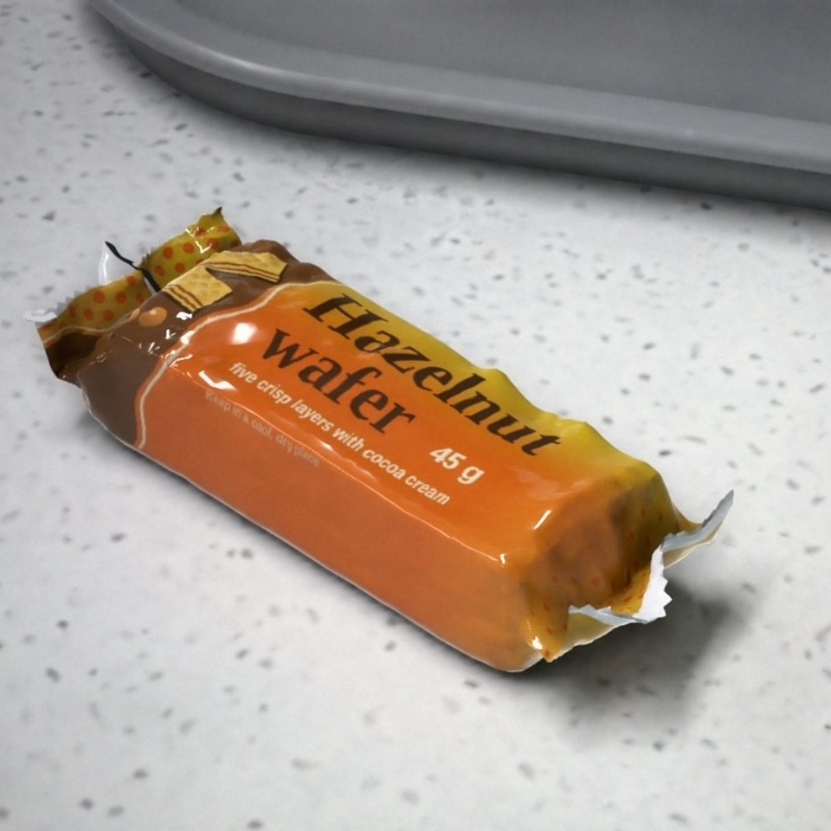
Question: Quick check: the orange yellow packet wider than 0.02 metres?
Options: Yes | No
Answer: Yes

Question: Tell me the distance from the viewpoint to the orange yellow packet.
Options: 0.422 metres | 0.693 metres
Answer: 0.693 metres

